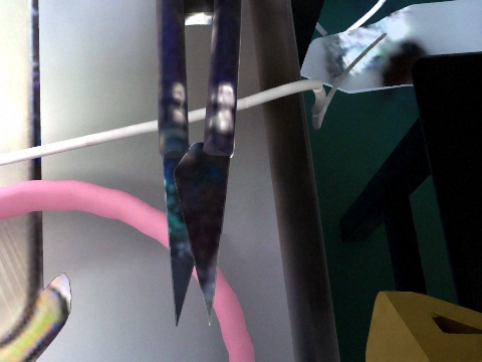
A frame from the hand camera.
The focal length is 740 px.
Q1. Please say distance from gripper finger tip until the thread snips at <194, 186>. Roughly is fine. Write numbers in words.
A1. Five centimetres

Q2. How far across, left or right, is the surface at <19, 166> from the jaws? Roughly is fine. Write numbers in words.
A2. Left by seven centimetres

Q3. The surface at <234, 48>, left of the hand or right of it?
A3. Right

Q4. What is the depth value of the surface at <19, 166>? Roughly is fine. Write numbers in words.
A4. Thirty-two centimetres

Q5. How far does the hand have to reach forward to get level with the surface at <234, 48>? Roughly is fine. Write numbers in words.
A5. Seven centimetres

